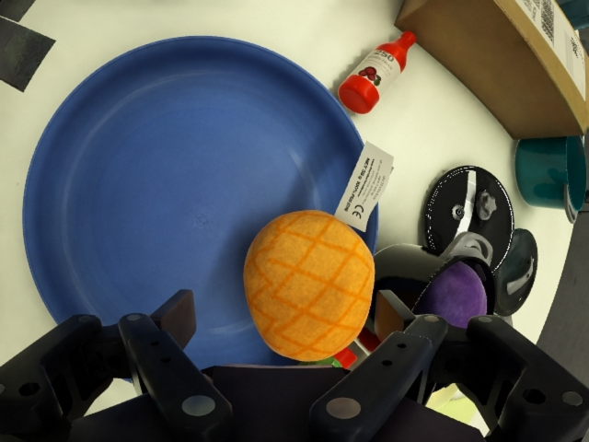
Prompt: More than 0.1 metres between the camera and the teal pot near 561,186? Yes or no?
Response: yes

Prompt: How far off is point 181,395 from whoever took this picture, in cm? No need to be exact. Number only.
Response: 5

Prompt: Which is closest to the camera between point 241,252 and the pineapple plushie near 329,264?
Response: pineapple plushie near 329,264

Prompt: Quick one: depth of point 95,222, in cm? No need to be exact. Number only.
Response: 18

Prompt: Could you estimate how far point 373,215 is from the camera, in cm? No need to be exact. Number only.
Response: 21

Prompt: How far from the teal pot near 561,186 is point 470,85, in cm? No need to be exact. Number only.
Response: 17

